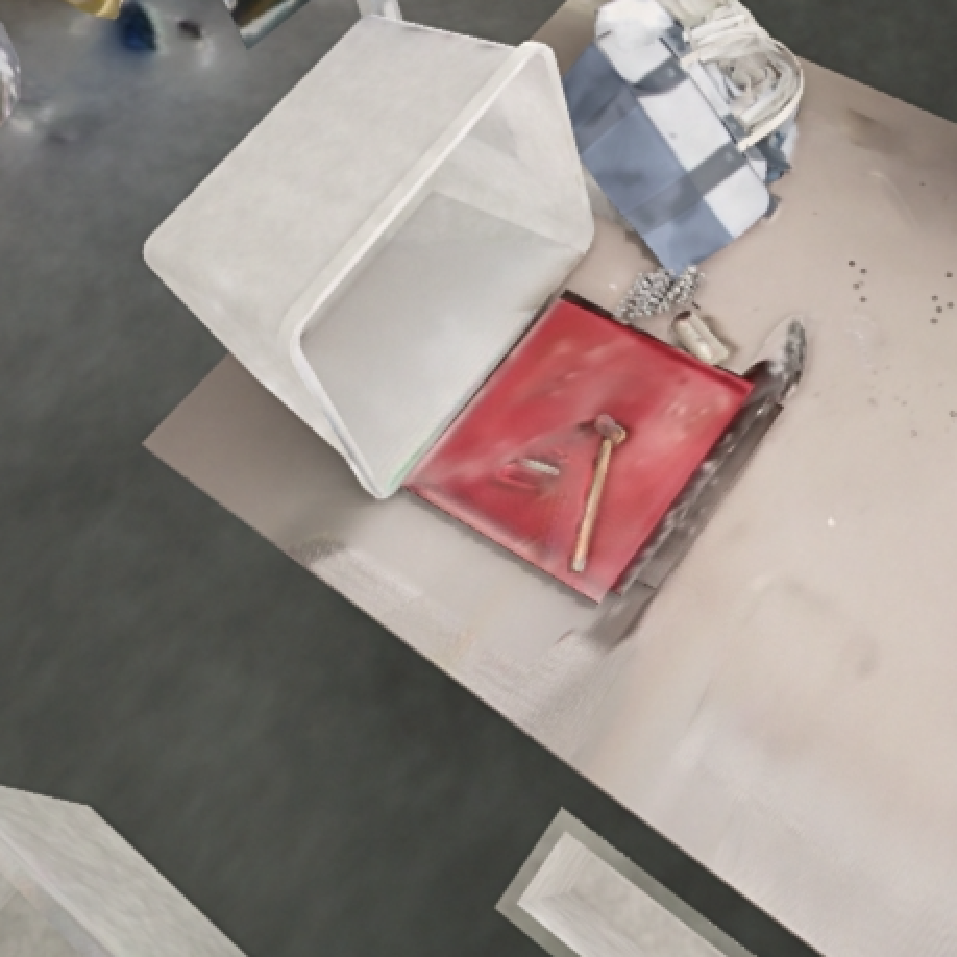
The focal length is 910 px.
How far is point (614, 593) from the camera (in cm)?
156.0
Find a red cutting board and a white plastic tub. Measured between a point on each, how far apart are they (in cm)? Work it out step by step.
Red cutting board: at (586, 384), depth ~ 168.4 cm
White plastic tub: at (317, 226), depth ~ 134.8 cm
Difference across the image ~ 45.4 cm
Depth difference = 168.4 - 134.8 = 33.6 cm
Straight-line distance = sqrt(difference across the image**2 + depth difference**2) = sqrt(45.4**2 + 33.6**2) = 56.5 cm
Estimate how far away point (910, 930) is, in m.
1.320
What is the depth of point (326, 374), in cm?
177.6
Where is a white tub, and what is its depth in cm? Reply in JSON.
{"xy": [651, 945], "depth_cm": 198.6}
